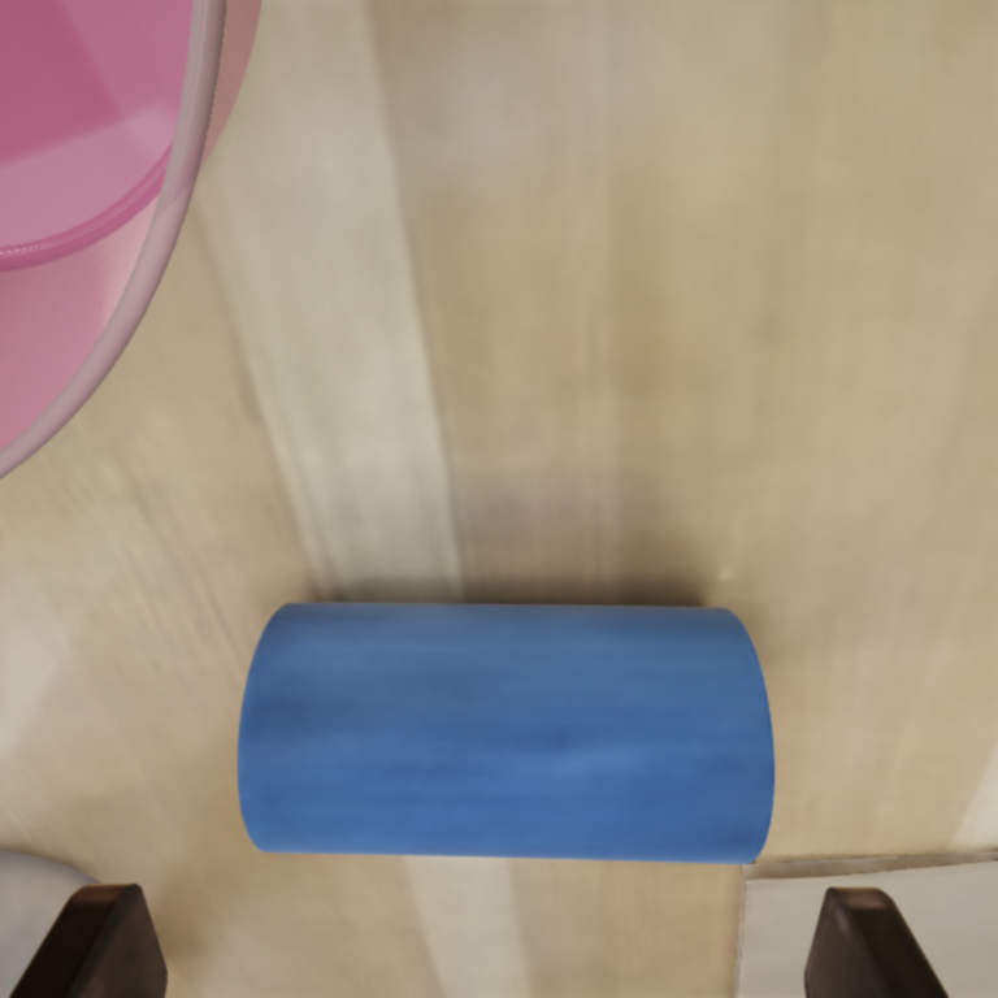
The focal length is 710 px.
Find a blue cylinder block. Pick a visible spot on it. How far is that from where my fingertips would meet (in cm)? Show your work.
Where the fingertips would meet: at (485, 845), depth: about 10.4 cm
Blue cylinder block: at (645, 686), depth: about 10.2 cm
Forward = object depth - fingertip depth = 10.2 - 10.4 = -0.2 cm
Right of the fingertips: about 2.3 cm
Down from the fingertips: about -2.4 cm
Straight-line distance = sqrt(forward^2 + right^2 + down^2) = sqrt((-0.2)^2 + 2.3^2 + (-2.4)^2) = 3.3 cm
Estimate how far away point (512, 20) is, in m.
0.081
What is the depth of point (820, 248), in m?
0.094
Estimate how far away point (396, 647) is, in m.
0.107
